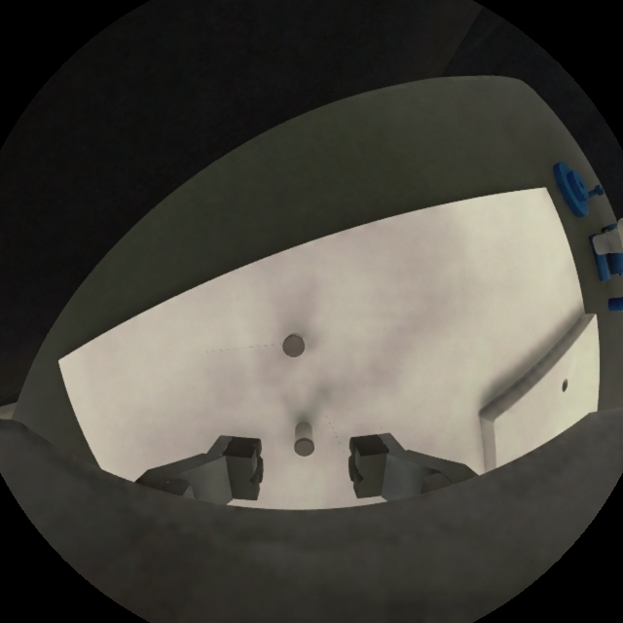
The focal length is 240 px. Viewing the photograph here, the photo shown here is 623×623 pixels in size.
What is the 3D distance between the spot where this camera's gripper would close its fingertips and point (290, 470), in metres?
0.029

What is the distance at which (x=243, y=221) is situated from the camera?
10.8cm

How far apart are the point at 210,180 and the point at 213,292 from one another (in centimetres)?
6.3

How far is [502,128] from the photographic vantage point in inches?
4.79

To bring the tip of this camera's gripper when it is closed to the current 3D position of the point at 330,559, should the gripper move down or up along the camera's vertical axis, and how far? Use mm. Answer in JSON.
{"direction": "up", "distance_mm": 22}

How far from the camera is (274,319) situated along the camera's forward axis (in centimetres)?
10.0

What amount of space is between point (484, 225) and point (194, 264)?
0.515ft

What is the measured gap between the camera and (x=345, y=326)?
0.331ft

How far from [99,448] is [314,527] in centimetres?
15.7

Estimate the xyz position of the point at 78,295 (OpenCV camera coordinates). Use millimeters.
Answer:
(-147, -10, 102)

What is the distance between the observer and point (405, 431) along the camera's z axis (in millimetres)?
100

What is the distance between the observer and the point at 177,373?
9.7cm

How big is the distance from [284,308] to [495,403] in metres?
0.124

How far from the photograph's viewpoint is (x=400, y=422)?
10.0 centimetres

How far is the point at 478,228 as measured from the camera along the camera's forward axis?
106mm

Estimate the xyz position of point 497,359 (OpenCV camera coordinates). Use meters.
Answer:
(0.102, 0.026, 0.103)

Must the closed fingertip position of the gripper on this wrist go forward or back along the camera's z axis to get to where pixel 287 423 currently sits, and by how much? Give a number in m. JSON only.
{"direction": "forward", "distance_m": 0.018}

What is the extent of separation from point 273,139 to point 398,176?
0.240ft

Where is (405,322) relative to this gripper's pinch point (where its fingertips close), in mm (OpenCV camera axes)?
(44, -48, 23)

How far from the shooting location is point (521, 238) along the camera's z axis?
0.355ft

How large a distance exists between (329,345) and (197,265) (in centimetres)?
7.3

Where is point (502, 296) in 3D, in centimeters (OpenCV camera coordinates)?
(10.7, -0.8, 10.5)
